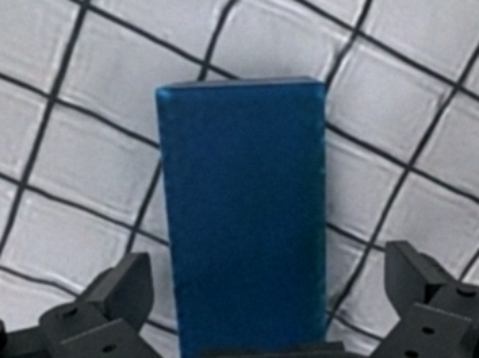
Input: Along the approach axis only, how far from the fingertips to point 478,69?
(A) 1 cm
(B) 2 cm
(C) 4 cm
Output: B
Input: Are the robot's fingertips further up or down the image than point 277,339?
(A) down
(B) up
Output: B
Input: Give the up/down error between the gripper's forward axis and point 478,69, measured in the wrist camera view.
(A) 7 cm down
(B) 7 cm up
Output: B
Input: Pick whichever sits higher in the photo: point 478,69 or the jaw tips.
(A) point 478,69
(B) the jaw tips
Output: A
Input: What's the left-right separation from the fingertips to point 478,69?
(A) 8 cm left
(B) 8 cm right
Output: B
